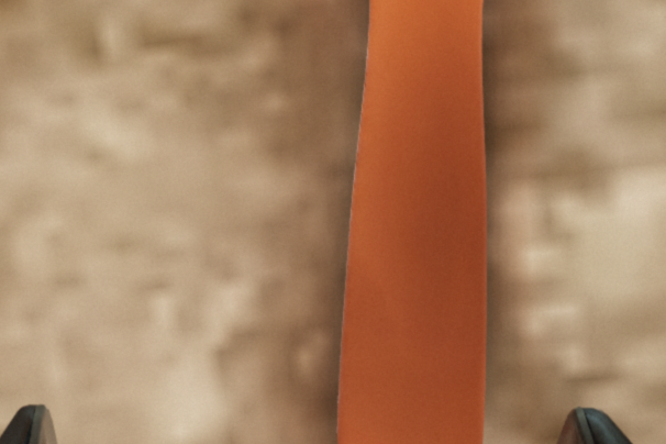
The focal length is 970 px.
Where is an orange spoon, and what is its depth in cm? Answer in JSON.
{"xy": [428, 269], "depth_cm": 14.7}
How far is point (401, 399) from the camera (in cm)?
15.0
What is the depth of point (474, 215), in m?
0.145
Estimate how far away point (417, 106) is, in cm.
14.5
